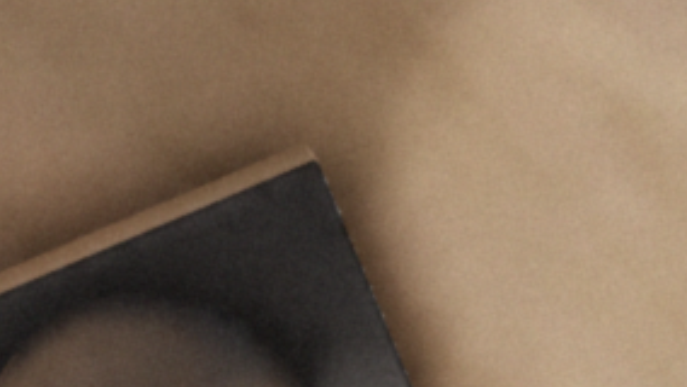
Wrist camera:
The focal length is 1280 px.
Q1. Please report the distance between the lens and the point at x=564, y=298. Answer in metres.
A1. 0.157 metres.

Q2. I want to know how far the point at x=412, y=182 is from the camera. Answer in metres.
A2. 0.153 metres.

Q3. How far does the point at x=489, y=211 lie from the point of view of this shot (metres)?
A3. 0.154 metres.

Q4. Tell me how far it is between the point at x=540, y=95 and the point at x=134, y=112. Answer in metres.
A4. 0.048 metres.

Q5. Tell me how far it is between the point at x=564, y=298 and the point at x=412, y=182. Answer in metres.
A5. 0.023 metres.

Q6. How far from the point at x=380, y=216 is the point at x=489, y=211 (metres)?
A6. 0.013 metres.

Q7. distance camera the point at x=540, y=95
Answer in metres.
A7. 0.153 metres.

